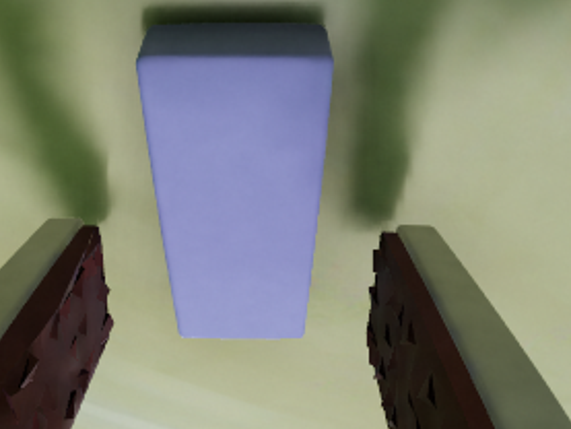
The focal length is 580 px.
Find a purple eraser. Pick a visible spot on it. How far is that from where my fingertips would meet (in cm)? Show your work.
Where the fingertips would meet: pixel (238, 284), depth ≈ 7.6 cm
Purple eraser: pixel (254, 236), depth ≈ 7.7 cm
Ahead = object depth - fingertip depth = 7.7 - 7.6 = 0.1 cm
Right of the fingertips ≈ 0.2 cm
Down from the fingertips ≈ -0.6 cm
Straight-line distance = sqrt(ahead^2 + right^2 + down^2) = sqrt(0.1^2 + 0.2^2 + (-0.6)^2) = 0.6 cm
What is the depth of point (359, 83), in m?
0.069
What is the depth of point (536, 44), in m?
0.063
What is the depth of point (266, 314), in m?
0.090
